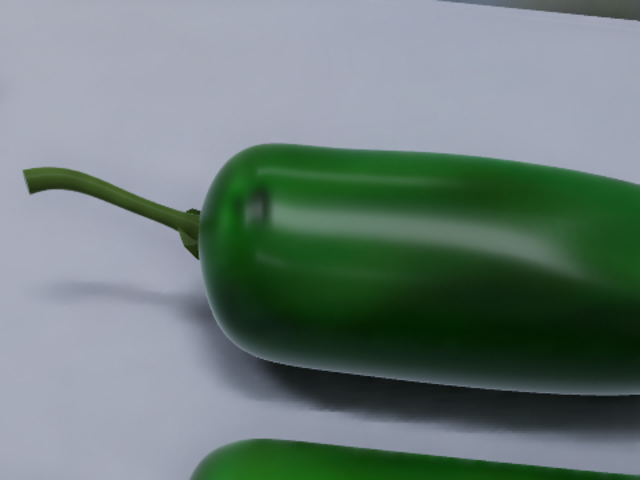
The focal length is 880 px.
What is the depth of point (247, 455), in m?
0.124
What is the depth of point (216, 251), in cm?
16.0
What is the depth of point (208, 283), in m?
0.163
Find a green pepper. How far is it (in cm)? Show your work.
Position in the image: (398, 240)
Edge pixels: (323, 370), (342, 148)
Size in the image = √((342 - 323)² + (370 - 148)²) = 223 px
True size ≈ 4.1 cm
Distance from the camera = focal length × true size / size in the image = 880 × 4.1 / 223 = 16.2 cm
